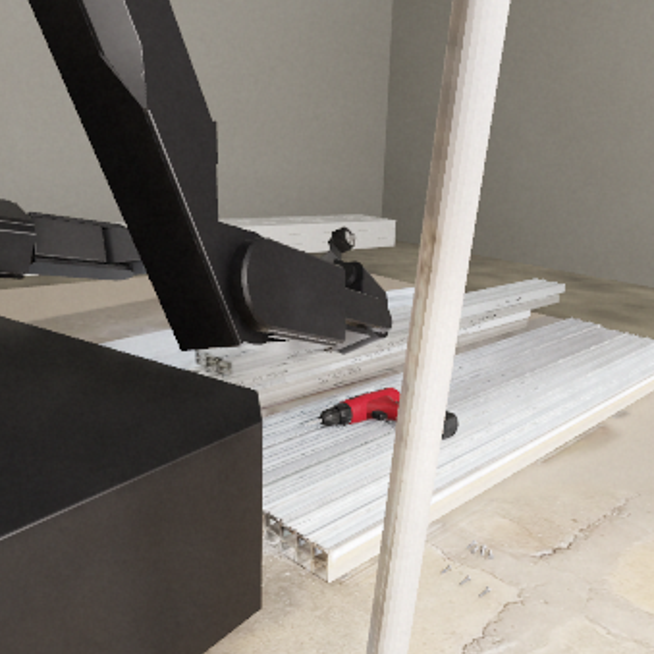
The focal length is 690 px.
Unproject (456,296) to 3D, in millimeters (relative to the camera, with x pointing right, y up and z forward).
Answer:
(77, 17, 392)

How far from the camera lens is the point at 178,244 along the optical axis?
56.6 cm

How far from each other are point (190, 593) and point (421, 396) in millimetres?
341

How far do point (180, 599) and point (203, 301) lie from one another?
0.862 ft

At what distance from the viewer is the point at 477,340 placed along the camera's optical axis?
1.888m

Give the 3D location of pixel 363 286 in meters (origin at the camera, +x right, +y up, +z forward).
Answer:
(0.050, 0.047, 0.844)

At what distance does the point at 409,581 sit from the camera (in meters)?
0.452

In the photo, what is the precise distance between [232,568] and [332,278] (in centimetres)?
29.5

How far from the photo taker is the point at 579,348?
1.670 meters

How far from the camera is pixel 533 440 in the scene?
1.133 m

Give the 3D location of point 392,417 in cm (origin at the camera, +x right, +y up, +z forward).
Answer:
(11.8, -15.8, 116.7)

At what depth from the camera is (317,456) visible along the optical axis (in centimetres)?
106.2

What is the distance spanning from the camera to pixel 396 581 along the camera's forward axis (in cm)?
45.0

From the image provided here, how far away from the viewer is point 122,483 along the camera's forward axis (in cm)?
54.4

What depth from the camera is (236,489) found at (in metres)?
0.651

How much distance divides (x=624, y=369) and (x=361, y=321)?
0.987m

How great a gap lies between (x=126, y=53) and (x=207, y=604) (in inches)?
18.61
